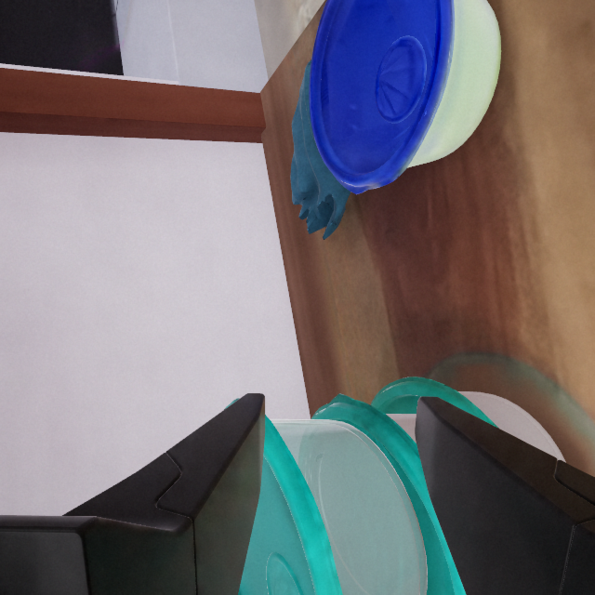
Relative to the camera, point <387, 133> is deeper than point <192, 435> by 0.201 m.
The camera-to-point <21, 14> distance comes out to 0.804 m.
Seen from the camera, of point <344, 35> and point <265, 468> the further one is point <344, 35>.
